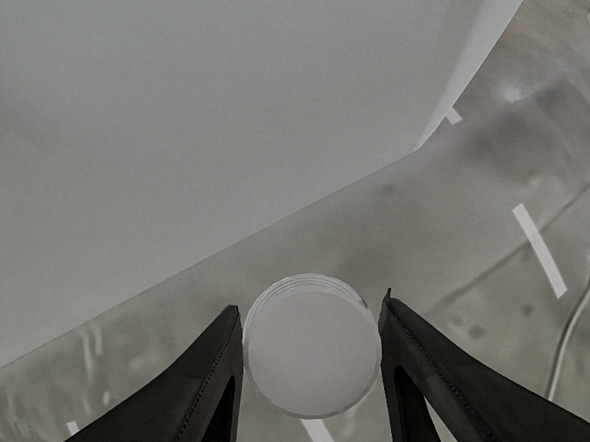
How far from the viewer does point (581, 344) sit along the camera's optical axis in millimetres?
270

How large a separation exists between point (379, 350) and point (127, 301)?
0.40 m

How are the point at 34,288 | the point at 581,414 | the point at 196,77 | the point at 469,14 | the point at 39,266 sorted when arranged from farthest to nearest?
the point at 581,414
the point at 34,288
the point at 39,266
the point at 469,14
the point at 196,77

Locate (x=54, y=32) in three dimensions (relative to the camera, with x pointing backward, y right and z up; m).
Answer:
(-0.073, -0.088, 0.069)

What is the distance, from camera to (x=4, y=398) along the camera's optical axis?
335mm

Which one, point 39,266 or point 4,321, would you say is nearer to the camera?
point 39,266

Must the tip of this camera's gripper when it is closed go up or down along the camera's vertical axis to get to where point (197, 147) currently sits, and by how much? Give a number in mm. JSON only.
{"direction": "up", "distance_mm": 73}

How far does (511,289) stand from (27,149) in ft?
1.53

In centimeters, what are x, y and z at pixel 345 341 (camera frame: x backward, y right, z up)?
(-6.2, 1.1, -2.6)

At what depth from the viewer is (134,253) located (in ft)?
0.86

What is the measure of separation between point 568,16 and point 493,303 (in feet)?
2.68

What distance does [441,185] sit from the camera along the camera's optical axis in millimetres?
362

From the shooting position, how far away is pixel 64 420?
0.32m

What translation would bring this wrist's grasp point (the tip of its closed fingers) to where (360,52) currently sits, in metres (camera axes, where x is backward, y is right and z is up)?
(-0.083, 0.036, 0.131)

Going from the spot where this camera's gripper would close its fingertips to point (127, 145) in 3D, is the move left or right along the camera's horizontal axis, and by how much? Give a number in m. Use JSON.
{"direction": "left", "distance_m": 0.096}

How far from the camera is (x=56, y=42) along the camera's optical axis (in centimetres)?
7.6

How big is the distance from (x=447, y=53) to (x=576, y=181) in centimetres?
35.5

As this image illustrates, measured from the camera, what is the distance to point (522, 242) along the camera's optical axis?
1.070 feet

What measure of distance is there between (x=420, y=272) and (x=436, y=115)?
0.18 meters

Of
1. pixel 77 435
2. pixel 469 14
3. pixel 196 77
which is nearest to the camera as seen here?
pixel 77 435

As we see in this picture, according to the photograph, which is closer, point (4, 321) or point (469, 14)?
point (469, 14)

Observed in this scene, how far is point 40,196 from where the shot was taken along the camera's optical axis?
13.6 centimetres

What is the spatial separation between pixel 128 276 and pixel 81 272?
0.220 feet

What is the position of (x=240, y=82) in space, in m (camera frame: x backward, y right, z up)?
(-0.149, -0.029, 0.073)

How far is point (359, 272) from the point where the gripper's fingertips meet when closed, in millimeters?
271

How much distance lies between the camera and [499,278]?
0.32 metres
